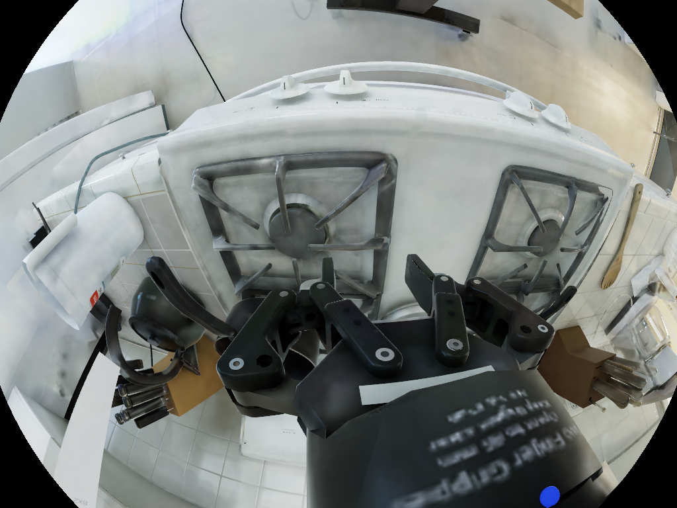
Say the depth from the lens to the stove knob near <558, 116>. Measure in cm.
23.0 cm
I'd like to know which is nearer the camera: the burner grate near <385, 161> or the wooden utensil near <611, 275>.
The burner grate
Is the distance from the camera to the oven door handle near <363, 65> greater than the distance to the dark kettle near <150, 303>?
No
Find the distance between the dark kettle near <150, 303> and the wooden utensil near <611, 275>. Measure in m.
0.987 m
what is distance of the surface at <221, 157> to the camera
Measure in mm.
277 mm
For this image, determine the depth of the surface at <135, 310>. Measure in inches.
14.2 in
